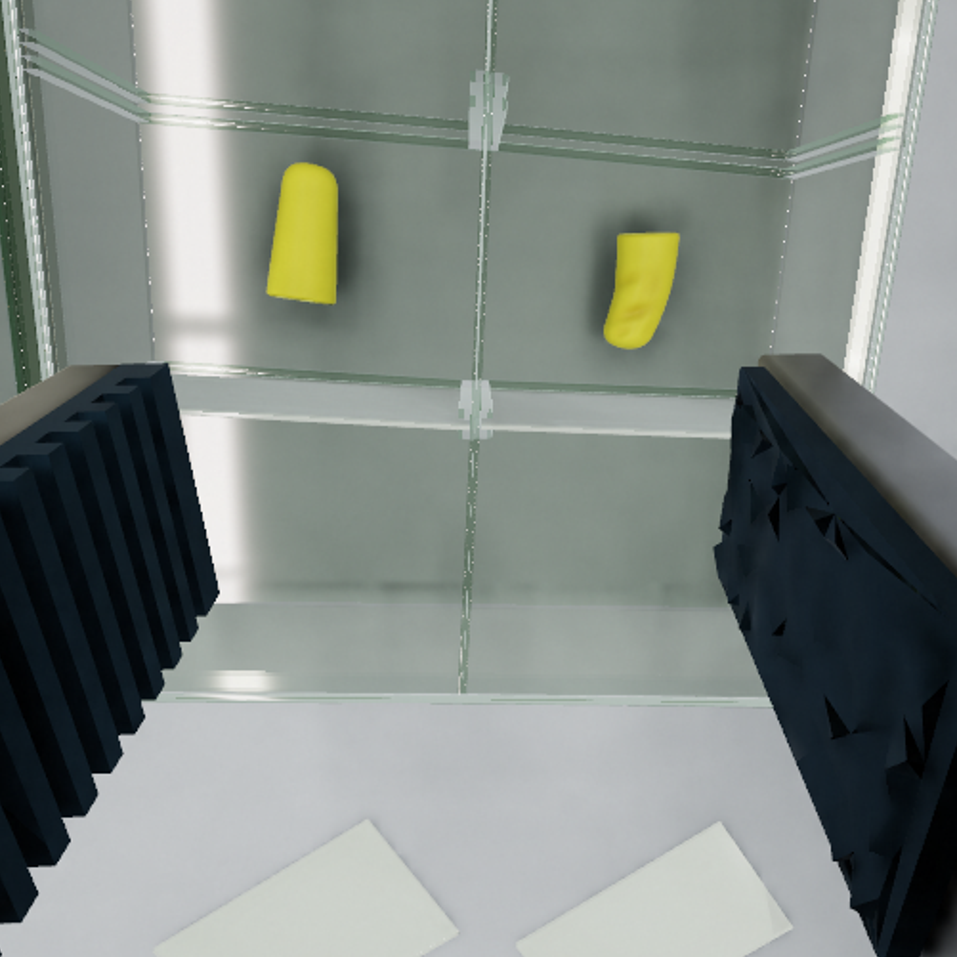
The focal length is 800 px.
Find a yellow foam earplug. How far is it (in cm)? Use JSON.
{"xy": [312, 262], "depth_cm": 14.5}
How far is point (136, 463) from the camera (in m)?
0.07
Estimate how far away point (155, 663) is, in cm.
6.6
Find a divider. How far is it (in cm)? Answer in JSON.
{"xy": [665, 411], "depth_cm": 14.9}
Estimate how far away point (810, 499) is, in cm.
5.4
